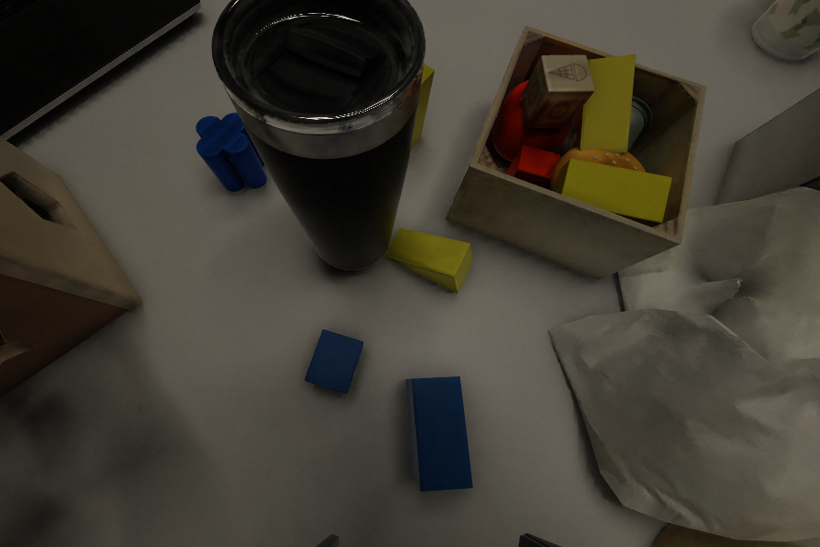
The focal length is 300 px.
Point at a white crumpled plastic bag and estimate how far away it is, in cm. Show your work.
Position in the image: (701, 465)
Opposite edges: (701, 313), (701, 530)
Apparent span = 530 - 313 = 217 px
True span ~ 11.9 cm
Depth = focal length * true span / apparent span = 300 * 11.9 / 217 = 16.5 cm
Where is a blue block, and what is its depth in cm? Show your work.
Position in the image: (433, 413)
Opposite edges: (409, 436), (466, 430)
Apparent span = sqrt((466 - 409)**2 + (436 - 430)**2) = 57 px
True span ~ 3.6 cm
Depth = focal length * true span / apparent span = 300 * 3.6 / 57 = 18.9 cm
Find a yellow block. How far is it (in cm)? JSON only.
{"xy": [450, 255], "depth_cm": 21.0}
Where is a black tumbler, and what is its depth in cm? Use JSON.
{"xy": [356, 173], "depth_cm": 11.3}
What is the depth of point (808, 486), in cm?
14.9
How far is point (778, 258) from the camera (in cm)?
17.6
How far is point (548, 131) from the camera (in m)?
0.216
